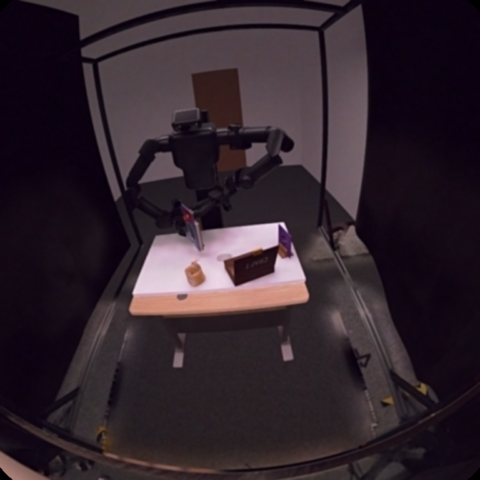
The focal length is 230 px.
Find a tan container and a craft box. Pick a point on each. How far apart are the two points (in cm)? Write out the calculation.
Tan container: pixel (194, 278), depth ≈ 96.2 cm
Craft box: pixel (242, 272), depth ≈ 92.2 cm
Difference in the image plane ≈ 20.8 cm
Depth difference = 96.2 - 92.2 = 4.0 cm
Distance = √(difference in the image plane² + depth difference²) = √(20.8² + 4.0²) = 21.2 cm
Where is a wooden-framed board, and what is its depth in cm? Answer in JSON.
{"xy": [188, 212], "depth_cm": 103.4}
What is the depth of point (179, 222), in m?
1.26
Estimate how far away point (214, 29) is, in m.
1.29
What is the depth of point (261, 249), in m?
0.85
